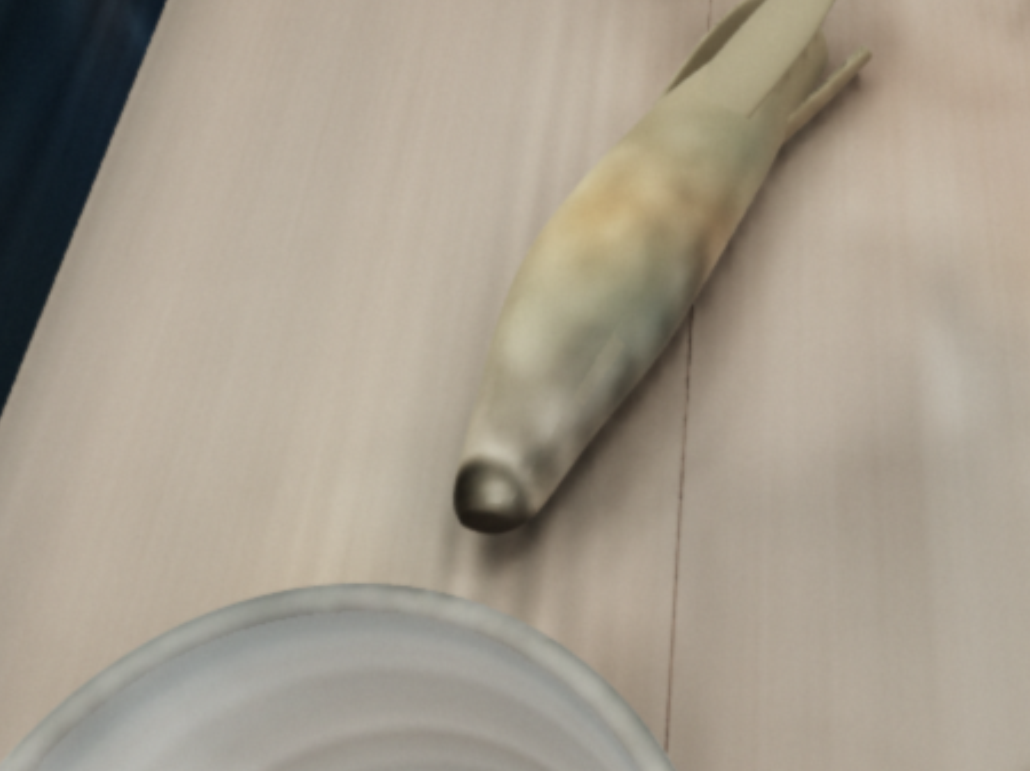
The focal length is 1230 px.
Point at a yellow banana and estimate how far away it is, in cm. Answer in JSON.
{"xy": [758, 90], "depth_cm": 26.8}
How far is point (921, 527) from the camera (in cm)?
23.9
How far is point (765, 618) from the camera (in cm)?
23.1
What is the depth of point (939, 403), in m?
0.254
